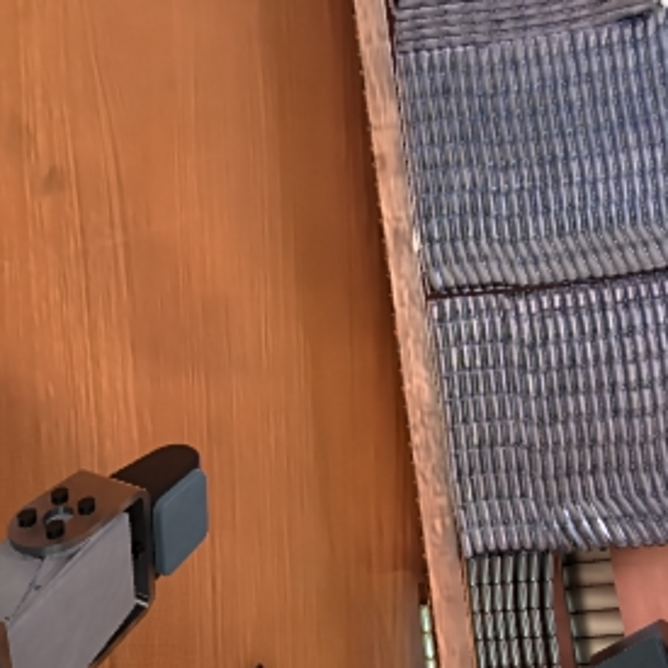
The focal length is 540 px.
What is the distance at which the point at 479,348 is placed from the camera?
176mm

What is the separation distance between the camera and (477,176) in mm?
171

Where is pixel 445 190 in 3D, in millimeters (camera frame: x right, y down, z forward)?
(37, -50, 173)

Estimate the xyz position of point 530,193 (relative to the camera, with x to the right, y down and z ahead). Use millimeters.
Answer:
(64, -48, 169)

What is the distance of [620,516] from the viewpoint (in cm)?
17.3

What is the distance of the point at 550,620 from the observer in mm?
180

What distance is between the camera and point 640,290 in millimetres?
168

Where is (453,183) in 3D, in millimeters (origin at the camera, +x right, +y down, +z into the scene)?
(40, -52, 172)

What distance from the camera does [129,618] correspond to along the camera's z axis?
0.465 ft

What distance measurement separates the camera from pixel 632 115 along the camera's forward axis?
0.540 ft

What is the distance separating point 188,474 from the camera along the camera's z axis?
150 millimetres

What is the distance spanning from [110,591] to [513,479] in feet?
0.384

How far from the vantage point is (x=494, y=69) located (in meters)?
0.169
